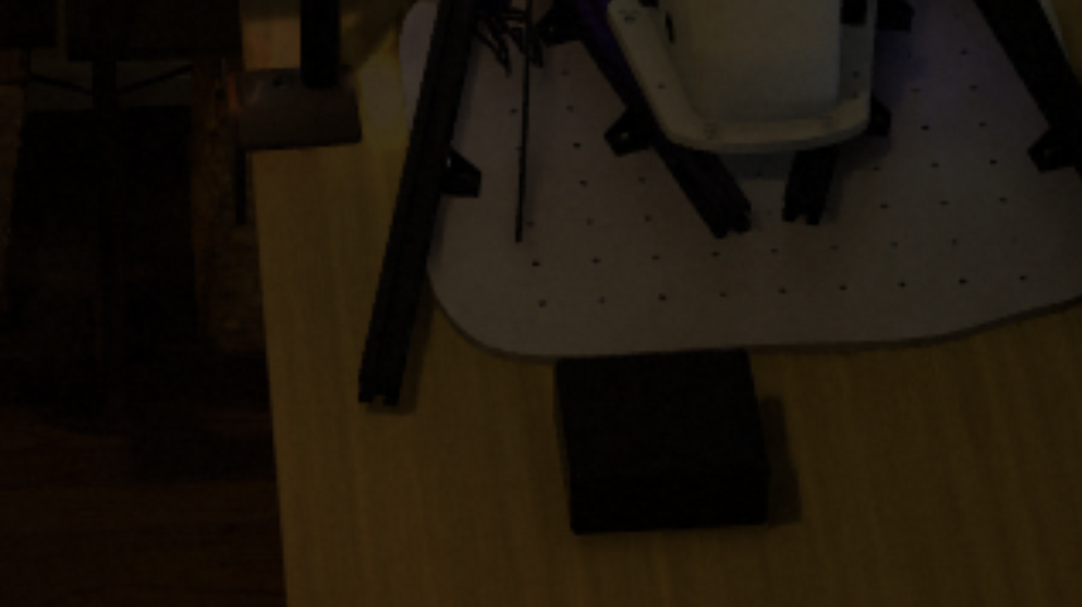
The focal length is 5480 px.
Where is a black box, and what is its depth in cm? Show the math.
Pixel: (619, 462)
Endpoints: (560, 447), (764, 435)
Apparent size = sqrt((764 - 560)**2 + (447 - 435)**2) = 204 px
True size ~ 12.9 cm
Depth = focal length * true size / apparent size = 5480 * 12.9 / 204 = 346.5 cm
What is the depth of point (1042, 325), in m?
3.62
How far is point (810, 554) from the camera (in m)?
3.45
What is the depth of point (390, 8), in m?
3.90
